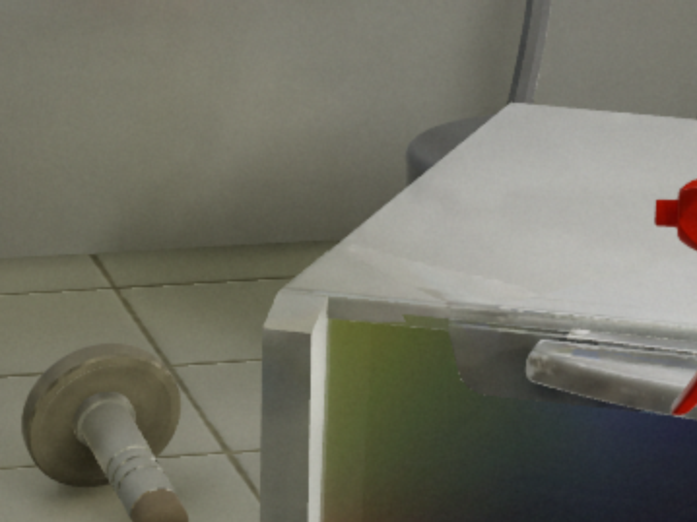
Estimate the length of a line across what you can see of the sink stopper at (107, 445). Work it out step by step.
True size ≈ 5.4 cm
Edge pixels: (27, 451), (168, 442)
Apparent size = √((168 − 27)² + (451 − 442)²) = 141 px
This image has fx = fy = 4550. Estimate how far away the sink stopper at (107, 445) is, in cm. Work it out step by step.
Depth = focal length × true size / apparent size = 4550 × 5.4 / 141 = 174.3 cm
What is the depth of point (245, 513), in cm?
165.7
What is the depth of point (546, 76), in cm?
200.6
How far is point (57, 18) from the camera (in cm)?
193.0
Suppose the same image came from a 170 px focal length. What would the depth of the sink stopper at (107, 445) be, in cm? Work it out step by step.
Depth = focal length × true size / apparent size = 170 × 5.4 / 141 = 6.5 cm
